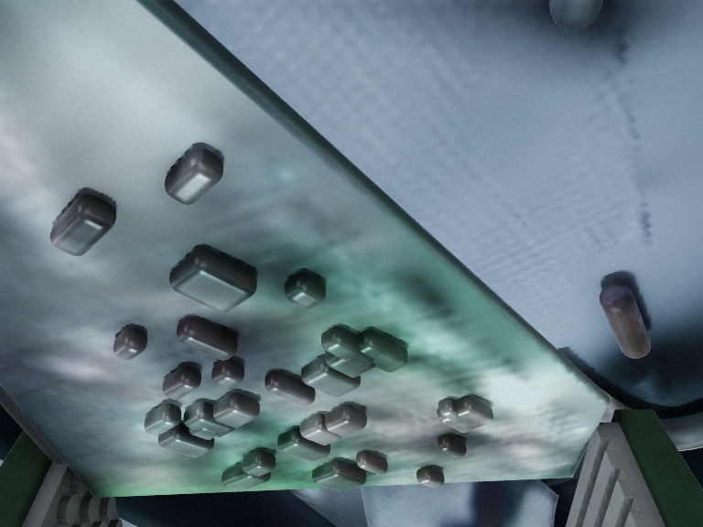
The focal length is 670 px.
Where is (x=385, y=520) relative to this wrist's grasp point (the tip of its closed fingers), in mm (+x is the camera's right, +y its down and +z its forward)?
(12, 54, 117)

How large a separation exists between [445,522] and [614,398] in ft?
0.23

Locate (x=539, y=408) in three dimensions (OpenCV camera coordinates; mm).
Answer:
(21, 16, 75)

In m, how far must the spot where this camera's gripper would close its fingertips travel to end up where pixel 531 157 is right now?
0.06

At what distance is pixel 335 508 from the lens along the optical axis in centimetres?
28.2

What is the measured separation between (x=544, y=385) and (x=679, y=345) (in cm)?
11.2

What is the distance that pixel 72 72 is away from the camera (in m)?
0.03

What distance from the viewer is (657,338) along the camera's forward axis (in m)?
0.16

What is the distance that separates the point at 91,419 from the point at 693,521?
0.06 meters

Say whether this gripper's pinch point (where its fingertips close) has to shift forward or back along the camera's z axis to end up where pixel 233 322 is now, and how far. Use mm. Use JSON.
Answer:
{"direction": "back", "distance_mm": 37}

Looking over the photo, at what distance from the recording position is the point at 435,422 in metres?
0.07

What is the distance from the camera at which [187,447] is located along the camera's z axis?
0.225 ft

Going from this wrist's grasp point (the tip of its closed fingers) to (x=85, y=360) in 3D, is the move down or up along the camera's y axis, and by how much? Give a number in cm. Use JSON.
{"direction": "up", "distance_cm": 1.8}

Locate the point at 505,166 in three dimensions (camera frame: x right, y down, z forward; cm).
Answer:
(2.8, -1.8, 12.1)

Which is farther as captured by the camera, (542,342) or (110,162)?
(542,342)

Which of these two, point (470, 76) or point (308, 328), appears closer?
point (308, 328)

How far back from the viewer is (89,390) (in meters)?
0.06

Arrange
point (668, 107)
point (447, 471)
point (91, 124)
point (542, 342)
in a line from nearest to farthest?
1. point (91, 124)
2. point (542, 342)
3. point (447, 471)
4. point (668, 107)

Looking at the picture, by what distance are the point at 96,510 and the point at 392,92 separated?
0.246 ft

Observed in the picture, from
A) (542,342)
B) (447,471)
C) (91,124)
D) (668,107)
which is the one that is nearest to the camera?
(91,124)

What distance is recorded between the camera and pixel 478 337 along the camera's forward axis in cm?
6.1

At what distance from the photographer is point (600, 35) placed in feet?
0.33

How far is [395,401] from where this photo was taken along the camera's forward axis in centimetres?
7.0

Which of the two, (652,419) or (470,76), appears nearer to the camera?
(652,419)

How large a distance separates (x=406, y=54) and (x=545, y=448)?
0.201 ft

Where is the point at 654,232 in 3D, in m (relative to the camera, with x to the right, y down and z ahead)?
(0.060, -0.006, 0.133)

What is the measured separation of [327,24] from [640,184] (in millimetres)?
65
